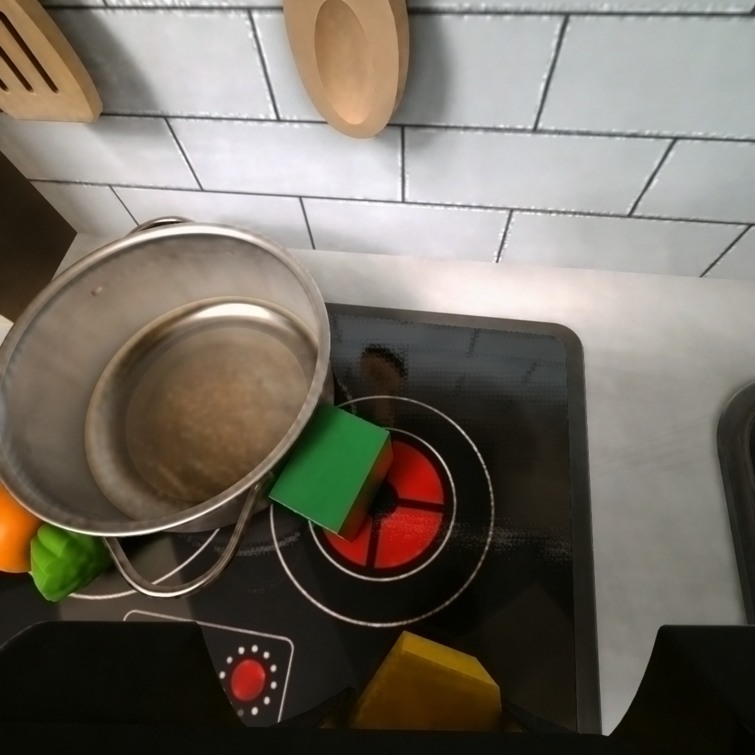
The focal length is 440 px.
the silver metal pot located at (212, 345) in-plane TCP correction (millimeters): left: 98, up: 91
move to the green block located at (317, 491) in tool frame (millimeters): left: 33, up: 56, forward: 24
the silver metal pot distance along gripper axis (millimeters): 101
